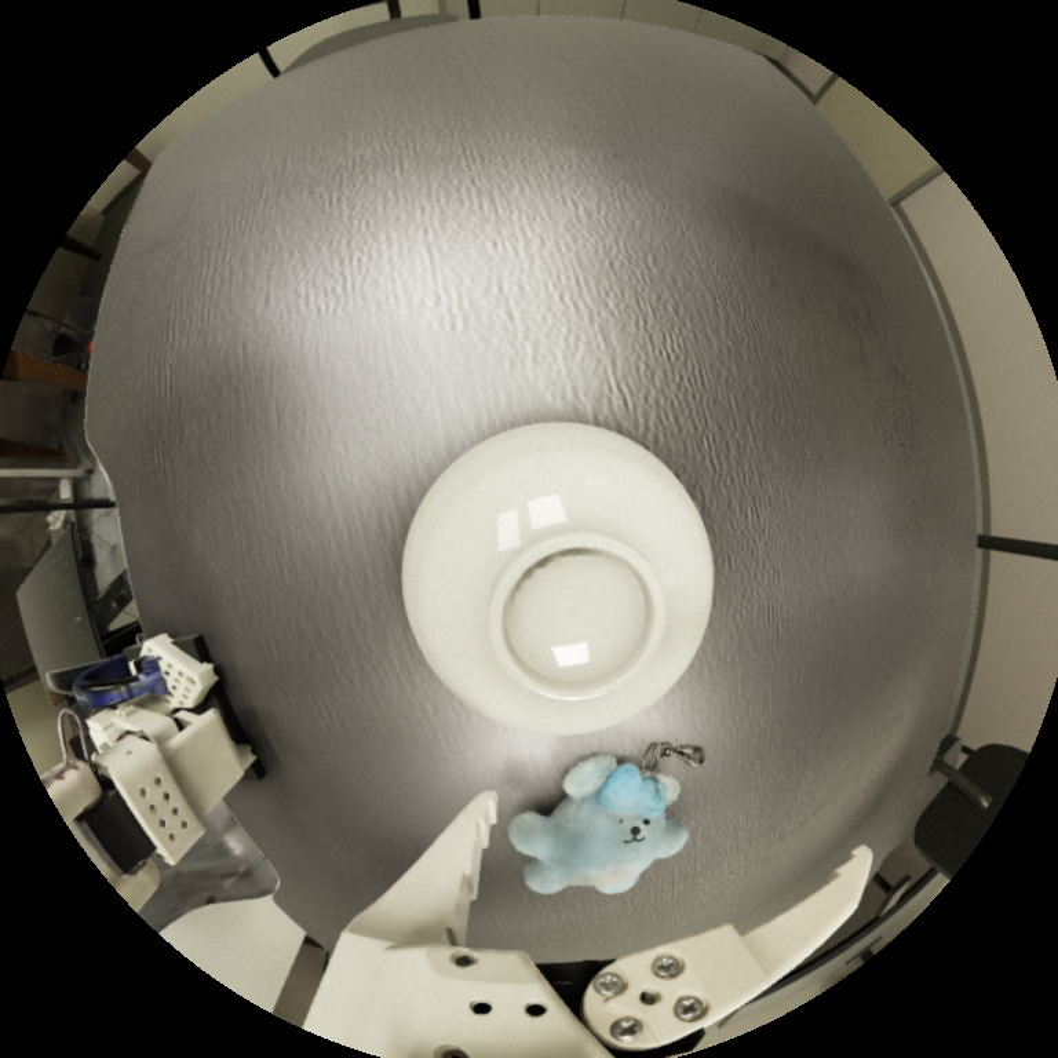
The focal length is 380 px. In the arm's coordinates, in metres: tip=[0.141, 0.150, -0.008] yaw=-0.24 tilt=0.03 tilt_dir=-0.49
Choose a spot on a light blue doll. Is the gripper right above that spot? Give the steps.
Light blue doll: pixel (609, 823)
Going straight down, the gripper lands at: (540, 731)
Offset right in the image ≈ 0.032 m
Offset up in the image ≈ -0.045 m
Image right, in the arm's axes = (cos(yaw), sin(yaw)) = (cos(-0.24), sin(-0.24)) = (0.971, -0.238)
Image up, in the arm's axes = (-sin(yaw), cos(yaw)) = (0.238, 0.971)
Move = offset right × image right + offset up × image up = 0.032 × (0.971, -0.238) + (-0.045) × (0.238, 0.971) = (0.020, -0.051) m
Goal = tip + move = (0.141, 0.150) + (0.020, -0.051) = (0.161, 0.099) m
Distance to move = √(0.020² + (-0.051)²) = 0.055 m
Lined up (within 0.02 m)? 0.055 ≥ 0.02, so no
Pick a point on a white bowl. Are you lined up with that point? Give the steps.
White bowl: pixel (566, 561)
Going straight down, the gripper lands at: (540, 731)
Offset right in the image ≈ 0.006 m
Offset up in the image ≈ 0.078 m
Image right, in the arm's axes = (cos(yaw), sin(yaw)) = (cos(-0.24), sin(-0.24)) = (0.971, -0.238)
Image up, in the arm's axes = (-sin(yaw), cos(yaw)) = (0.238, 0.971)
Move = offset right × image right + offset up × image up = 0.006 × (0.971, -0.238) + 0.078 × (0.238, 0.971) = (0.024, 0.074) m
Goal = tip + move = (0.141, 0.150) + (0.024, 0.074) = (0.165, 0.224) m
Distance to move = √(0.024² + 0.074²) = 0.078 m
Lined up (within 0.02 m)? 0.078 ≥ 0.02, so no
